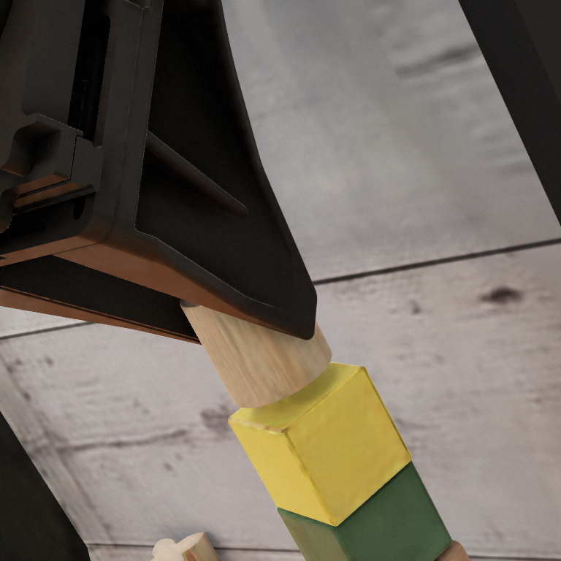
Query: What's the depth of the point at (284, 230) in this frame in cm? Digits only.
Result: 30
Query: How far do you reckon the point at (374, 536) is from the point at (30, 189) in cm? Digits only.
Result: 14
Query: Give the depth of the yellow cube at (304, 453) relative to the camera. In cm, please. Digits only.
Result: 31
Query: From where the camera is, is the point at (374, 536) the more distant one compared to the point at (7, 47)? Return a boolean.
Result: True
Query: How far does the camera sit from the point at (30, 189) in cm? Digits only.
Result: 24
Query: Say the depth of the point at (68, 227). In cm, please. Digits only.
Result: 24
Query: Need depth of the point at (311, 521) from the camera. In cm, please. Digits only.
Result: 33
